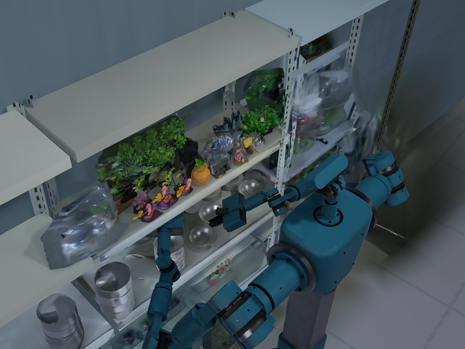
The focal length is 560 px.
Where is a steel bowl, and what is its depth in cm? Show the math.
Location: (199, 236)
Opposite edges: (189, 237), (216, 237)
Size in the image = 216 - 189 = 27 px
Actual size ≈ 11.4 cm
Distance = focal length × actual size / size in the image = 560 × 11.4 / 27 = 236.4 cm
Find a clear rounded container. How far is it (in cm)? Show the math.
Location: (95, 205)
Opposite edges: (43, 249), (116, 206)
Size in the image = √((116 - 43)² + (249 - 206)²) = 85 px
Actual size ≈ 28.0 cm
Distance = focal length × actual size / size in the image = 560 × 28.0 / 85 = 184.5 cm
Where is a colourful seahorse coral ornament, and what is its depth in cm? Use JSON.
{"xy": [148, 216], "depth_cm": 194.2}
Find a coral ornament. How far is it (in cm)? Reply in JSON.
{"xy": [167, 200], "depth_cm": 200.3}
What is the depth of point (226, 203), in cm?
225.4
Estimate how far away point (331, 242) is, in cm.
162.5
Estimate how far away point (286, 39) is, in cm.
201.7
